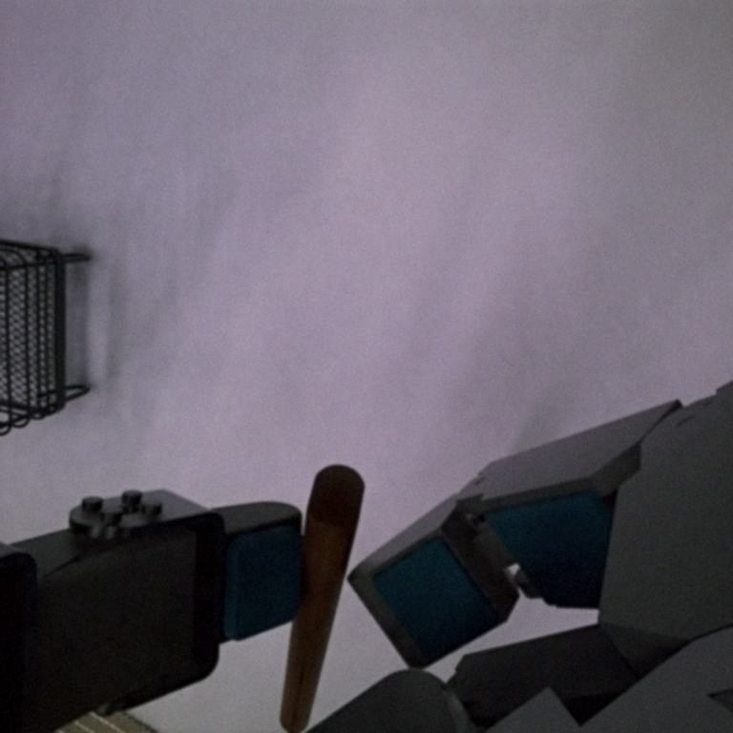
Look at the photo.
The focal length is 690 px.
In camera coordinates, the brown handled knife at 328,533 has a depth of 6 inches.
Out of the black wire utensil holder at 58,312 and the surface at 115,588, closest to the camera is the surface at 115,588.
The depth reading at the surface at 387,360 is 12 inches.
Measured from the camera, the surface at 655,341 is 11 inches away.
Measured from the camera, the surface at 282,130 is 12 inches away.
